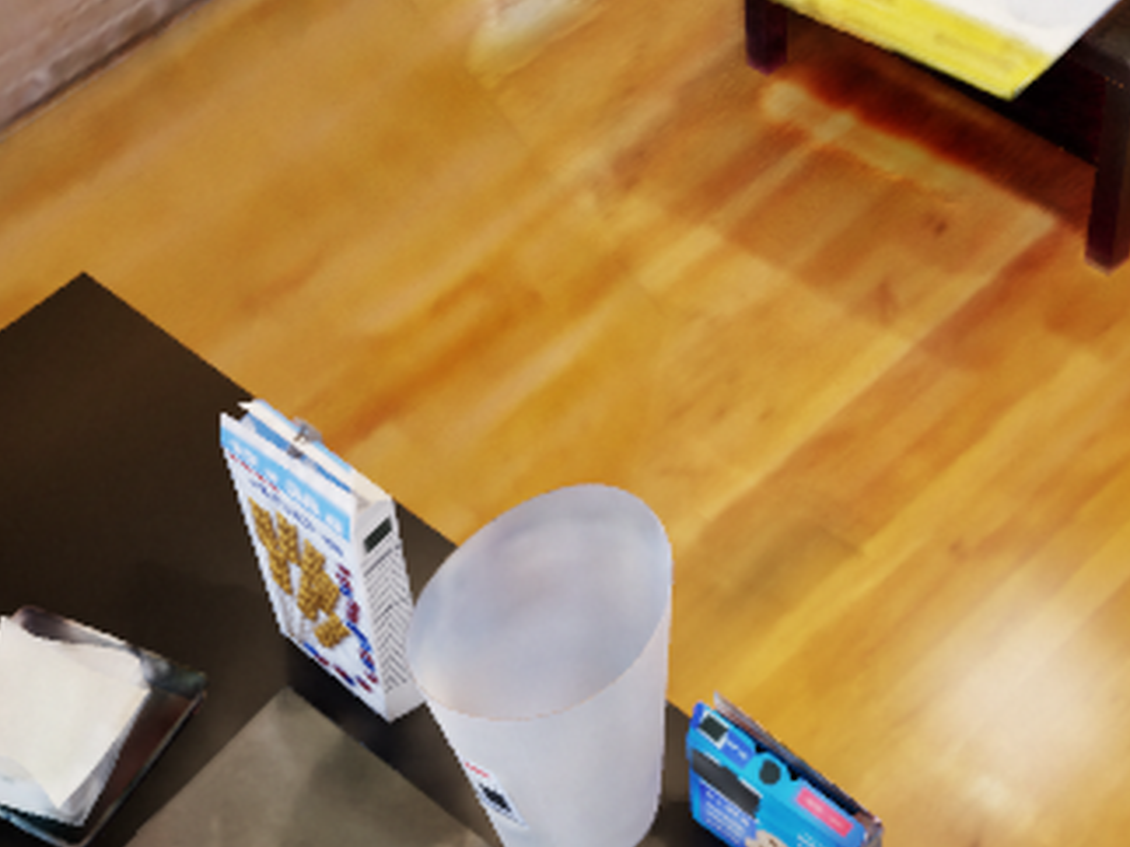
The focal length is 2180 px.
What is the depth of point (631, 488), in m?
3.256
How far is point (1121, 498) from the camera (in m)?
3.142
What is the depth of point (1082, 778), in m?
2.869
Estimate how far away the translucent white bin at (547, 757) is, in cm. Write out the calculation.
Real size ≈ 21.3 cm
Edge pixels: (413, 680), (667, 680)
Size in the image = 667 - 413 = 254 px
Distance from the camera = focal length * real size / size in the image = 2180 * 21.3 / 254 = 182.8 cm
